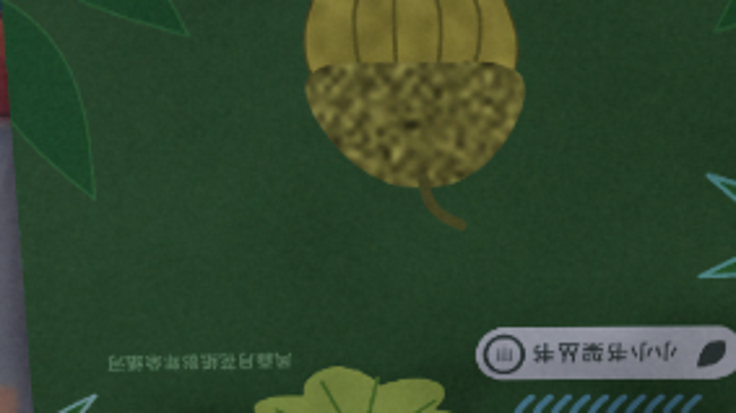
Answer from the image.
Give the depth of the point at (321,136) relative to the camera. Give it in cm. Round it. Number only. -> 16
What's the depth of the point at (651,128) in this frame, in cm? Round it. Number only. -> 16
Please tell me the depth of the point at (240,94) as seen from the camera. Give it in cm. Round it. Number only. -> 16
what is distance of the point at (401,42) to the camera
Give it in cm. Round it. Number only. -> 16
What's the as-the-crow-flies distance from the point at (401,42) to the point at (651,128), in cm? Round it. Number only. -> 5
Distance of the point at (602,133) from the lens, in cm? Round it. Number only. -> 16
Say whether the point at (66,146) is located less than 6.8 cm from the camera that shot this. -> no
